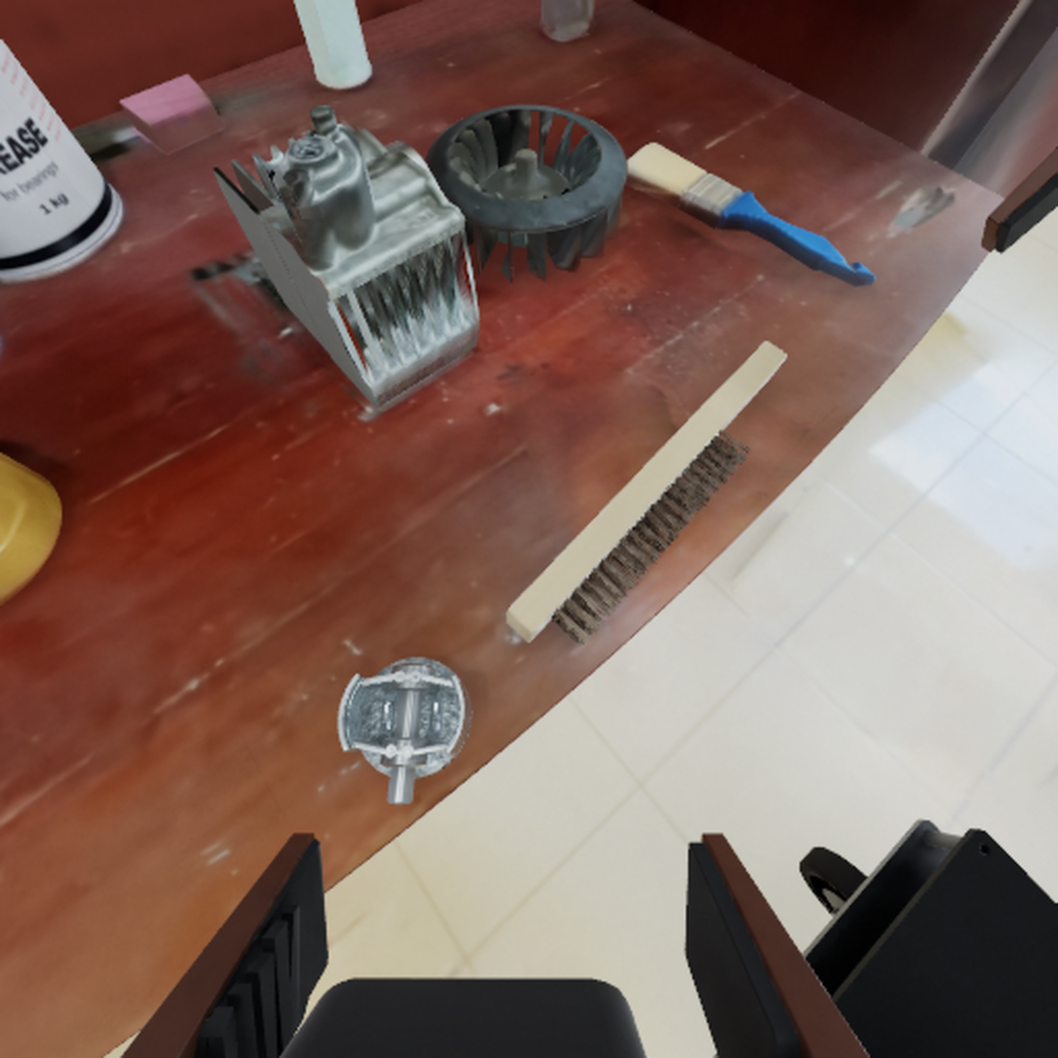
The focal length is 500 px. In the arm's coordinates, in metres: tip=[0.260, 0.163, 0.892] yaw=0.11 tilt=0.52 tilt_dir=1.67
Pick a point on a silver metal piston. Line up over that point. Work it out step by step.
Silver metal piston: at (403, 744)
Spot straight below the gripper: (525, 764)
Gap right in the picture ≈ -0.045 m
Gap up in the picture ≈ 0.029 m
Picture right, in the arm's axes = (cos(yaw), sin(yaw)) = (cos(0.11), sin(0.11)) = (0.994, 0.110)
Picture up, in the arm's axes = (-sin(yaw), cos(yaw)) = (-0.110, 0.994)
Move = gap right × picture right + gap up × picture up = -0.045 × (0.994, 0.110) + 0.029 × (-0.110, 0.994) = (-0.048, 0.024) m
Target = tip + move = (0.260, 0.163) + (-0.048, 0.024) = (0.212, 0.187) m
Length of the move = √((-0.048)² + 0.024²) = 0.054 m
Lined up before moving (within 0.02 m)? 0.054 ≥ 0.02, so no
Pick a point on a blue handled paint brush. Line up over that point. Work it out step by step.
Blue handled paint brush: at (703, 197)
Spot straight below the gripper: (525, 764)
Gap right in the picture ≈ 0.133 m
Gap up in the picture ≈ 0.396 m
Picture right, in the arm's axes = (cos(yaw), sin(yaw)) = (cos(0.11), sin(0.11)) = (0.994, 0.110)
Picture up, in the arm's axes = (-sin(yaw), cos(yaw)) = (-0.110, 0.994)
Move = gap right × picture right + gap up × picture up = 0.133 × (0.994, 0.110) + 0.396 × (-0.110, 0.994) = (0.089, 0.408) m
Target = tip + move = (0.260, 0.163) + (0.089, 0.408) = (0.349, 0.571) m
Length of the move = √(0.089² + 0.408²) = 0.418 m
Lined up before moving (within 0.02 m)? 0.418 ≥ 0.02, so no
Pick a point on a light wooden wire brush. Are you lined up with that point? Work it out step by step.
Light wooden wire brush: at (598, 536)
Spot straight below the gripper: (525, 764)
Gap right in the picture ≈ 0.037 m
Gap up in the picture ≈ 0.120 m
Picture right, in the arm's axes = (cos(yaw), sin(yaw)) = (cos(0.11), sin(0.11)) = (0.994, 0.110)
Picture up, in the arm's axes = (-sin(yaw), cos(yaw)) = (-0.110, 0.994)
Move = gap right × picture right + gap up × picture up = 0.037 × (0.994, 0.110) + 0.120 × (-0.110, 0.994) = (0.024, 0.123) m
Target = tip + move = (0.260, 0.163) + (0.024, 0.123) = (0.284, 0.286) m
Length of the move = √(0.024² + 0.123²) = 0.125 m
Lined up (within 0.02 m)? 0.125 ≥ 0.02, so no
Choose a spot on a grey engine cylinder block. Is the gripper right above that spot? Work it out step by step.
Grey engine cylinder block: at (372, 238)
Spot straight below the gripper: (525, 764)
Gap right in the picture ≈ -0.066 m
Gap up in the picture ≈ 0.241 m
Picture right, in the arm's axes = (cos(yaw), sin(yaw)) = (cos(0.11), sin(0.11)) = (0.994, 0.110)
Picture up, in the arm's axes = (-sin(yaw), cos(yaw)) = (-0.110, 0.994)
Move = gap right × picture right + gap up × picture up = -0.066 × (0.994, 0.110) + 0.241 × (-0.110, 0.994) = (-0.092, 0.232) m
Target = tip + move = (0.260, 0.163) + (-0.092, 0.232) = (0.168, 0.395) m
Length of the move = √((-0.092)² + 0.232²) = 0.250 m
Lined up (within 0.02 m)? 0.250 ≥ 0.02, so no
